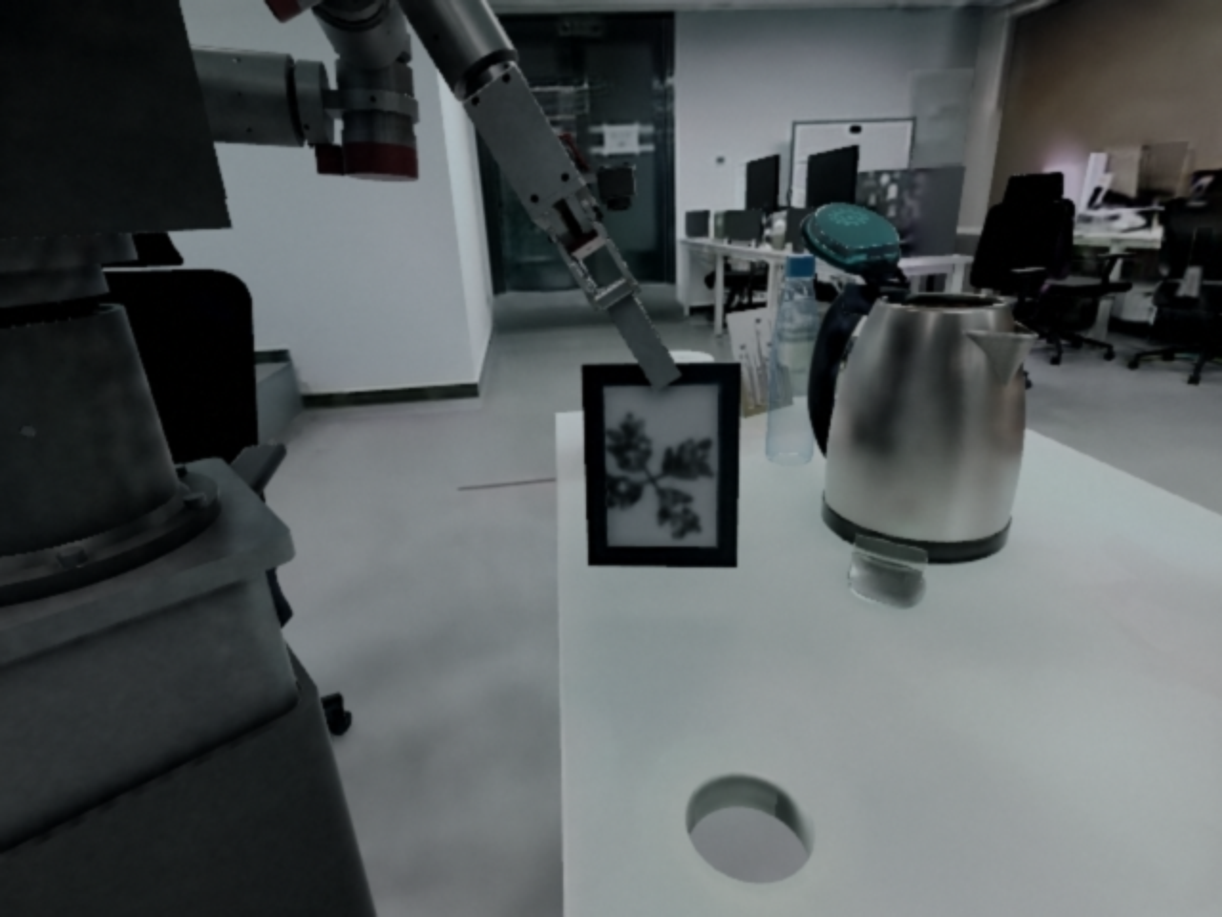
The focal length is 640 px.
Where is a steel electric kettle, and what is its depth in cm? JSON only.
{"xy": [944, 495], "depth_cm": 49.7}
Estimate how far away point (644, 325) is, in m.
0.427
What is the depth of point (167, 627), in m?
0.309
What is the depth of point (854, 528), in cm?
54.7
